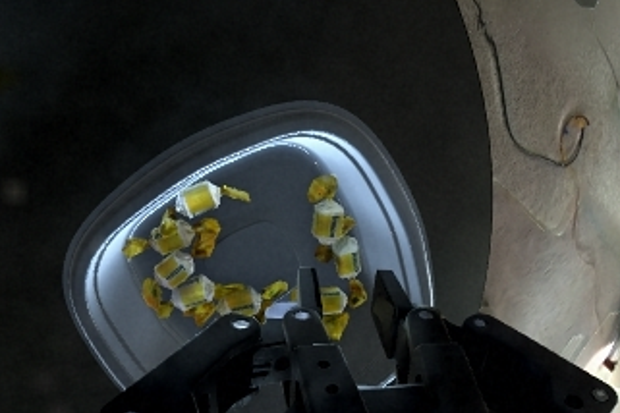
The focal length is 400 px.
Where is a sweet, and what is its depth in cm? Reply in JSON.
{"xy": [327, 211], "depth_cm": 22.1}
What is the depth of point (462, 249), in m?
0.269
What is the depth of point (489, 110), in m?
1.075
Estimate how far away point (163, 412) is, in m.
0.078
